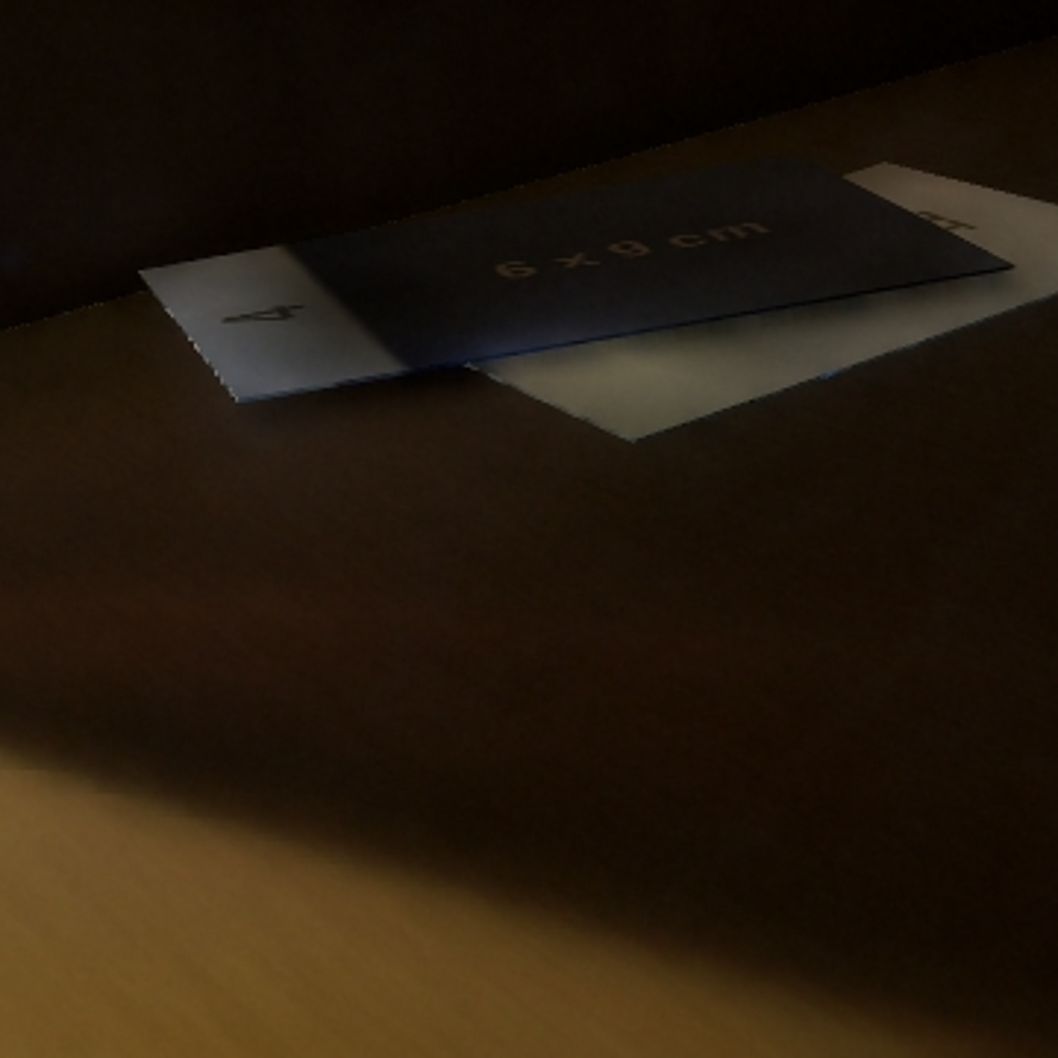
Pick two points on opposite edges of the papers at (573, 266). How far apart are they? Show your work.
Real size ≈ 9.8 cm
Endpoints: (185, 334), (907, 209)
Size in pixels = sqrt((907 - 185)^2 + (334 - 209)^2) = 733 px
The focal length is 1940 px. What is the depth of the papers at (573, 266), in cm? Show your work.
Depth = focal length * real size / size in pixels = 1940 * 9.8 / 733 = 25.9 cm
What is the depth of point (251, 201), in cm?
26.9
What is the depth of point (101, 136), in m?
0.253
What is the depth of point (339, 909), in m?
0.134
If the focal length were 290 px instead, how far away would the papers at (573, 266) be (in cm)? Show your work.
Depth = focal length * real size / size in pixels = 290 * 9.8 / 733 = 3.9 cm
